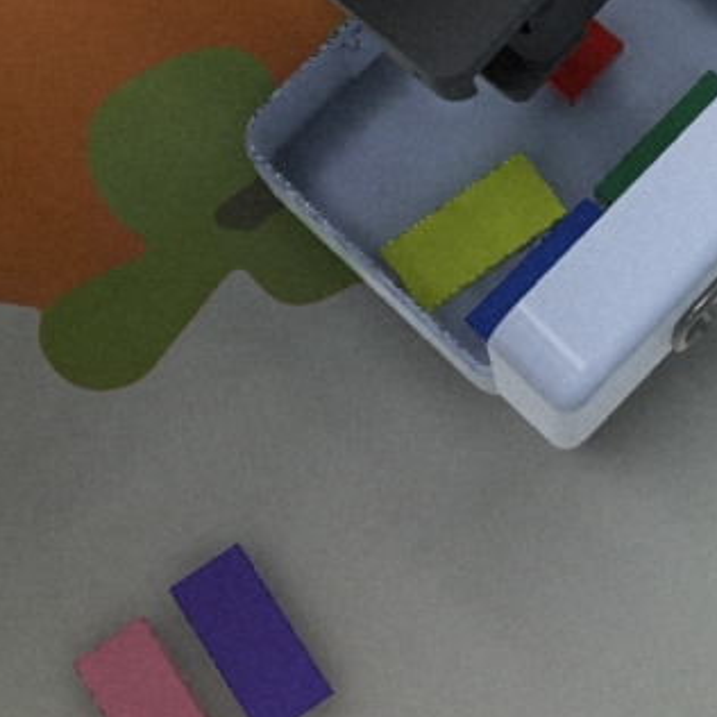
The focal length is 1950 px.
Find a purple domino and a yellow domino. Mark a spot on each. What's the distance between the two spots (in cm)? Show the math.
Purple domino: pixel (262, 659), depth ≈ 48.2 cm
Yellow domino: pixel (459, 262), depth ≈ 49.7 cm
Offset in the image plane ≈ 10.9 cm
Depth offset = 49.7 − 48.2 = 1.5 cm
Total distance = √(offset in the image plane² + depth offset²) = √(10.9² + 1.5²) = 11.0 cm
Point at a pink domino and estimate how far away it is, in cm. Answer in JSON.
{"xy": [155, 711], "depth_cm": 48.0}
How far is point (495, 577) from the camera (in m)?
0.491
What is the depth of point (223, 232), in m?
0.513
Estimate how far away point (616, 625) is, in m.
0.487
